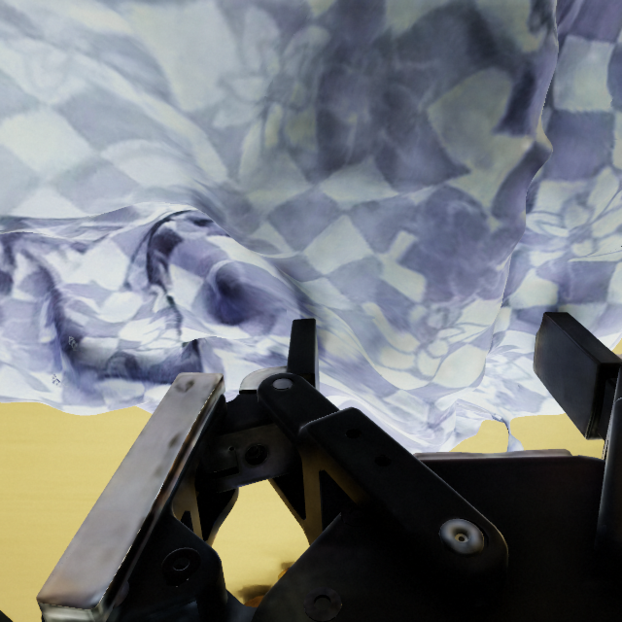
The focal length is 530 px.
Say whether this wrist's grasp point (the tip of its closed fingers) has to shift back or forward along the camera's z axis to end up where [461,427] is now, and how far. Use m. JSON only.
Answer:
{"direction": "forward", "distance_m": 0.070}

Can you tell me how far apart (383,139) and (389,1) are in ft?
0.08

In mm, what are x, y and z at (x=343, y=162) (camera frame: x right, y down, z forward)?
(7, -31, 111)

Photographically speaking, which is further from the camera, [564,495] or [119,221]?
[119,221]

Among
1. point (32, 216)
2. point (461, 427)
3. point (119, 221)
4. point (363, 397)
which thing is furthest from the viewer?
point (461, 427)

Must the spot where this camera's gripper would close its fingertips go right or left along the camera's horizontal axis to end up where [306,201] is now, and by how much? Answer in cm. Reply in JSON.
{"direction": "left", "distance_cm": 3.7}

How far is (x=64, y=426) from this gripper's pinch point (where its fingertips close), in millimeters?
219

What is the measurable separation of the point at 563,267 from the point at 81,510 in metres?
0.34

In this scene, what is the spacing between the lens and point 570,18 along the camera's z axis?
11.5 cm

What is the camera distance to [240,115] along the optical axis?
97mm

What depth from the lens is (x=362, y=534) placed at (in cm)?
8.2

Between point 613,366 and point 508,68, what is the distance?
73 millimetres

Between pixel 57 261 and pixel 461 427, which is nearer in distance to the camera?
pixel 57 261

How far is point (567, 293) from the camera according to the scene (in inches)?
6.04

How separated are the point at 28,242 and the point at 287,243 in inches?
3.19

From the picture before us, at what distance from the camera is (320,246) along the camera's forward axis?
5.10 inches

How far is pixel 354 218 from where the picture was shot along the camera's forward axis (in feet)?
0.41

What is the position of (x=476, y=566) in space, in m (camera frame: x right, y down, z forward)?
(0.021, 0.033, 0.068)

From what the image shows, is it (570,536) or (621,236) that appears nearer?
(570,536)

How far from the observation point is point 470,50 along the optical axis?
0.10 meters

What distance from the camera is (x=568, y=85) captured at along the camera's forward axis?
0.12 meters

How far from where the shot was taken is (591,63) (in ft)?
0.40

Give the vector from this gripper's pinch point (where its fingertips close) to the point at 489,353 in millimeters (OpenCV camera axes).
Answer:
(23, 7, 2)

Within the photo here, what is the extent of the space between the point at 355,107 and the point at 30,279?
112mm

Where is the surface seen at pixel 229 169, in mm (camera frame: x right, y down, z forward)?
(-16, -28, 105)

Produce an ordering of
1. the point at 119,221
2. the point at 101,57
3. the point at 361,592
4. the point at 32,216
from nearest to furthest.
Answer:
the point at 361,592
the point at 101,57
the point at 32,216
the point at 119,221

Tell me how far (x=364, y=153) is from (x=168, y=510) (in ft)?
0.26
